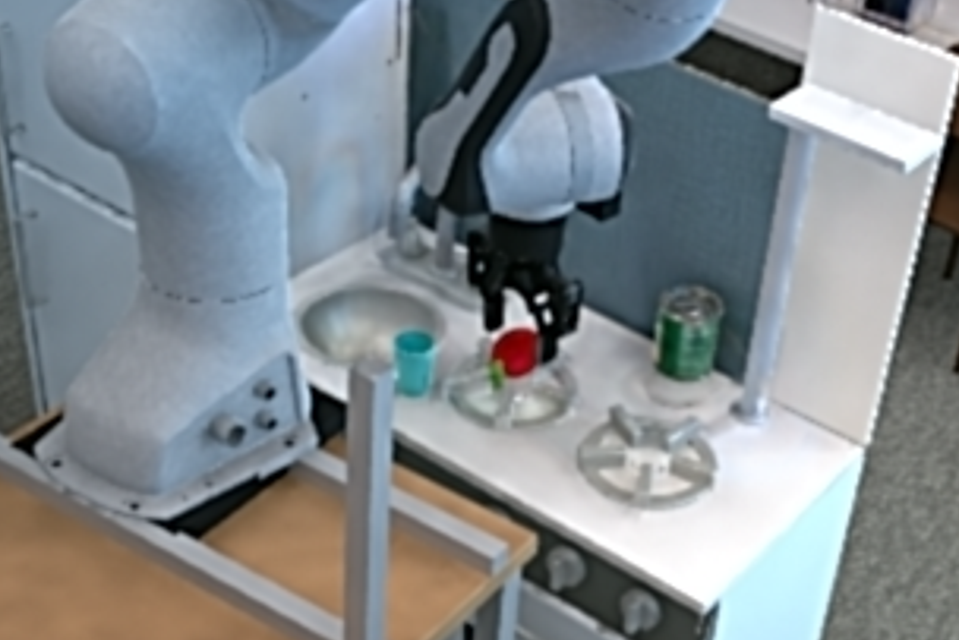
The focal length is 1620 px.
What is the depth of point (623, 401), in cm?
162.2
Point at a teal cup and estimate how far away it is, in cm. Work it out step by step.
Position in the image: (411, 345)
Edge pixels: (414, 331), (414, 396)
Apparent span = 396 - 331 = 65 px
Actual span ~ 6.3 cm
Depth = focal length * actual span / apparent span = 1620 * 6.3 / 65 = 157.0 cm
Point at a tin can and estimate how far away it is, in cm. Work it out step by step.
Position in the image: (695, 320)
Edge pixels: (682, 380), (693, 286)
Apparent span = sqrt((693 - 682)**2 + (380 - 286)**2) = 95 px
Actual span ~ 9.7 cm
Depth = focal length * actual span / apparent span = 1620 * 9.7 / 95 = 165.4 cm
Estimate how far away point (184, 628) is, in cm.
115.3
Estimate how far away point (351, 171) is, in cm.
173.2
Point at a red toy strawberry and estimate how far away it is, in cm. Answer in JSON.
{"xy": [503, 364], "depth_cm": 158.0}
